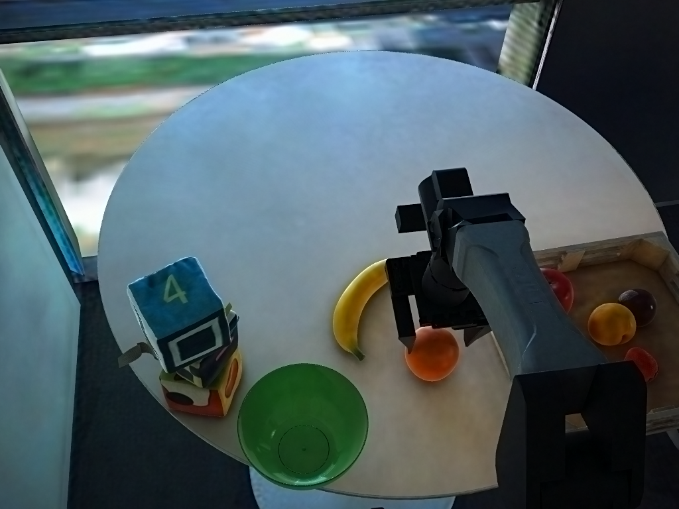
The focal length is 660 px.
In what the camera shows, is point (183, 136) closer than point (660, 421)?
No

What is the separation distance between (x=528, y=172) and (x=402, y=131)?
238 millimetres

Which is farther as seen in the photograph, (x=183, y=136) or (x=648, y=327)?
(x=183, y=136)

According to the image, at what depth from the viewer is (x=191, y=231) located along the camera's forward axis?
105.9 centimetres

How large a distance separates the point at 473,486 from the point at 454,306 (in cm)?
22.8

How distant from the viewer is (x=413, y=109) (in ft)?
4.134

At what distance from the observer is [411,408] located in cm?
87.8

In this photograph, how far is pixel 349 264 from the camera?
1.025 m

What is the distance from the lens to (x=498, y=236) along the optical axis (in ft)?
1.956

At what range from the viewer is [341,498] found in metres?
1.846

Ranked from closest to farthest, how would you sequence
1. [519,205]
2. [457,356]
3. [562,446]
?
[562,446] → [457,356] → [519,205]

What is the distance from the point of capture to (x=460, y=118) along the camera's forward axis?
1247 mm

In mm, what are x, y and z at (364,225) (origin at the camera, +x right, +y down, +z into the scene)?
(40, -48, 1077)

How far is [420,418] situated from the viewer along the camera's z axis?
870 mm

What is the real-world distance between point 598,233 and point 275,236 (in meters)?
0.524

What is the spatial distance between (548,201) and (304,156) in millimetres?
427

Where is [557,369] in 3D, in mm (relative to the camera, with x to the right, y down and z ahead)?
(157, 83, 476)
